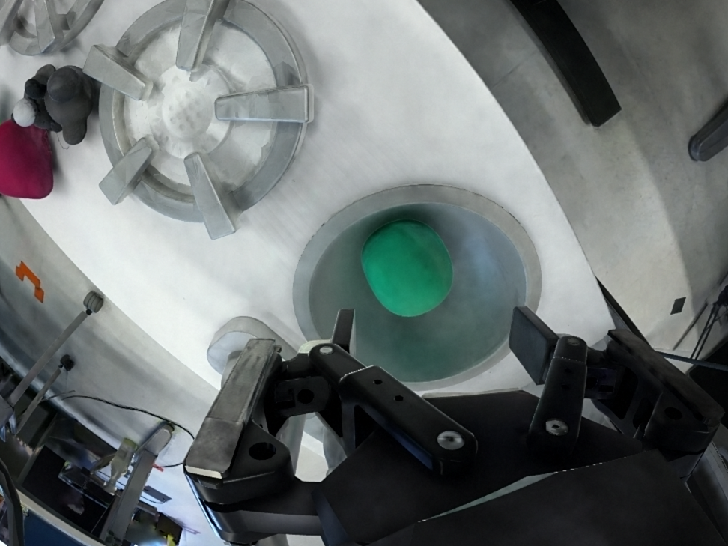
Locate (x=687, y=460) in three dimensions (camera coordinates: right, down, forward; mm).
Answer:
(90, 53, 60)

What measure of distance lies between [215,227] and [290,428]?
14.5cm

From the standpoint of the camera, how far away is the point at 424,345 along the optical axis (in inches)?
11.23

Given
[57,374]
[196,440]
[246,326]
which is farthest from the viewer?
[57,374]

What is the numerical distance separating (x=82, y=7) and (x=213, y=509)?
0.834ft

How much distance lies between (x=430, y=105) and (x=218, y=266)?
0.533ft

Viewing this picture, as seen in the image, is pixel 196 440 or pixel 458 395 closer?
pixel 196 440

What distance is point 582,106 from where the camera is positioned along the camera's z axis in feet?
1.701

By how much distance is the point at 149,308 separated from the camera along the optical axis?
244mm

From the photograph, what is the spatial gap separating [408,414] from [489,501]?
1.63 inches

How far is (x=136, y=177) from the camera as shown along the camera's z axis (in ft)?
0.554

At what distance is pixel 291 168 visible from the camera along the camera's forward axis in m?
0.187

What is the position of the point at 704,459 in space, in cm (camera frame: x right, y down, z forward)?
(20.7, 11.5, 12.4)

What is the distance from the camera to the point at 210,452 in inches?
2.53

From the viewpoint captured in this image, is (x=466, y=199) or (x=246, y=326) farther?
(x=246, y=326)

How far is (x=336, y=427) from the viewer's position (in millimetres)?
111

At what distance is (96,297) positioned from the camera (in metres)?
0.804
